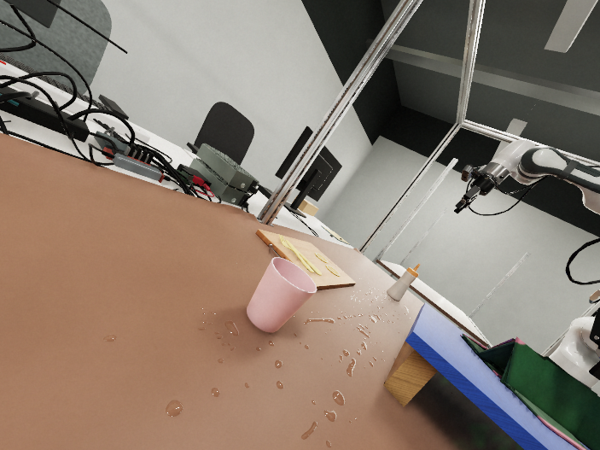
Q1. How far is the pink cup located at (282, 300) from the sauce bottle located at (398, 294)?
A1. 0.909 m

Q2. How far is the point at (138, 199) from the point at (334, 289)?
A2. 0.510 m

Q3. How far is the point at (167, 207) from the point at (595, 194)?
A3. 1.269 m

